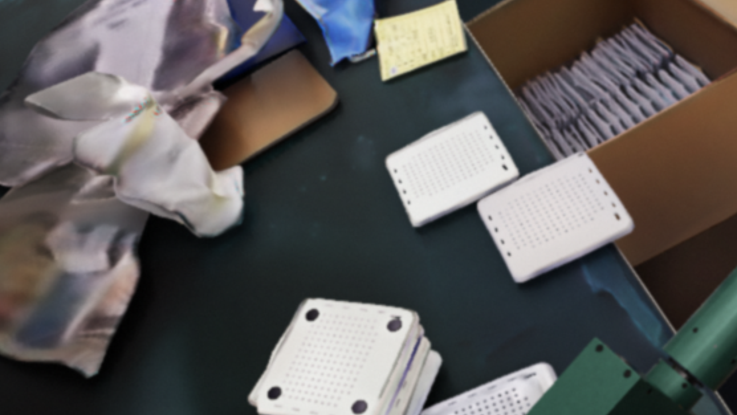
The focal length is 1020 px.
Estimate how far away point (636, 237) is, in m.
1.329
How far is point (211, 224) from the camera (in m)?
1.093
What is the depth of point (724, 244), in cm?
157.8
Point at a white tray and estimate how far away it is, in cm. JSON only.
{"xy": [469, 138], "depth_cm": 105.4}
